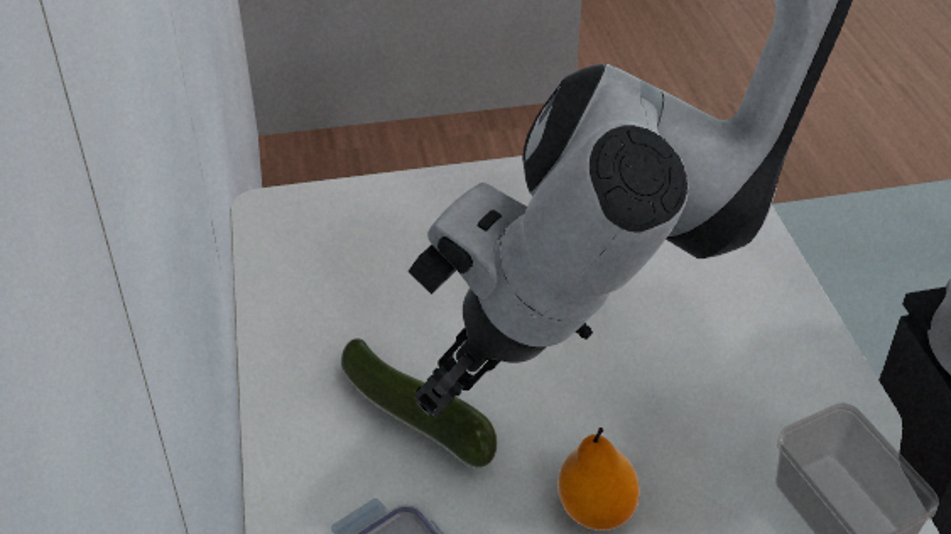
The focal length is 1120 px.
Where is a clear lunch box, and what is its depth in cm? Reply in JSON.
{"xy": [865, 490], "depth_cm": 97.2}
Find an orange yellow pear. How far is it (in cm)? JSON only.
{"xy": [595, 470], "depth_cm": 90.1}
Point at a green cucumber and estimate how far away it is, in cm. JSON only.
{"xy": [456, 431], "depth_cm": 96.3}
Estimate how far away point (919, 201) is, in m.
2.343
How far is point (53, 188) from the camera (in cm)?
38.1
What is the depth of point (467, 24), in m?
2.420
